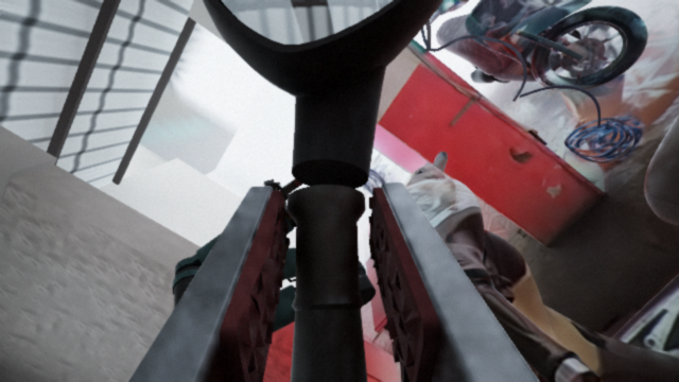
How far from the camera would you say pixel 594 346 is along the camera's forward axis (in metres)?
0.555

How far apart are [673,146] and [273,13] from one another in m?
0.756

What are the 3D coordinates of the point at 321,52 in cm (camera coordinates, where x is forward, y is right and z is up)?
(6.2, -0.4, 2.9)

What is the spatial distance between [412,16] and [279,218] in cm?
5.7

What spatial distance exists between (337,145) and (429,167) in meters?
0.670

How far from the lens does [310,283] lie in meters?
0.062

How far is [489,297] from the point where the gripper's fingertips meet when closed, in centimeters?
30.6

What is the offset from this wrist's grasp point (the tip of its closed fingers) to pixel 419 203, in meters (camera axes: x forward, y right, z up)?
(0.414, 0.134, -0.013)

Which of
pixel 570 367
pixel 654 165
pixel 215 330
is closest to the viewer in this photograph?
pixel 215 330

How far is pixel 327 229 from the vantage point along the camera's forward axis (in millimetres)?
65

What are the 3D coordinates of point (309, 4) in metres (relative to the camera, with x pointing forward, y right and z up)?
(0.070, -0.007, 0.044)

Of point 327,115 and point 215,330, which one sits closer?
point 215,330

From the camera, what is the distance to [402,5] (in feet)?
0.216

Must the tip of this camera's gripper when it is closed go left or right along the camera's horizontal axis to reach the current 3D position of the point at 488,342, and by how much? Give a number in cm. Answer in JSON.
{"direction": "right", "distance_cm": 1.9}

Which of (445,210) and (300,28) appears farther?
(445,210)

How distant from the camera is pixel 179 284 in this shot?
498 mm

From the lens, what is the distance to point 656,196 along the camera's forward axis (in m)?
0.524

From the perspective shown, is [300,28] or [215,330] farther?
[300,28]

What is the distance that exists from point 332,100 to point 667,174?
0.716m

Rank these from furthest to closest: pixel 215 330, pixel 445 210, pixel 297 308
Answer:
pixel 445 210 → pixel 297 308 → pixel 215 330

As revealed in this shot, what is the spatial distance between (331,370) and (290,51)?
0.063 meters

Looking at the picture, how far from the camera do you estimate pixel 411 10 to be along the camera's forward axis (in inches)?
2.73

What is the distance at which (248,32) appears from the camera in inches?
2.51

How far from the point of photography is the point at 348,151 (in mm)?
67

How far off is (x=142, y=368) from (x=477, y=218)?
49.6 centimetres

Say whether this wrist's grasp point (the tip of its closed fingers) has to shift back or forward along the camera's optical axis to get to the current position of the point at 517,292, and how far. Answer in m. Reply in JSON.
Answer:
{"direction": "forward", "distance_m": 0.370}

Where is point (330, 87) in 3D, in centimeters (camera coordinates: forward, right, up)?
(7.2, -0.2, 2.5)
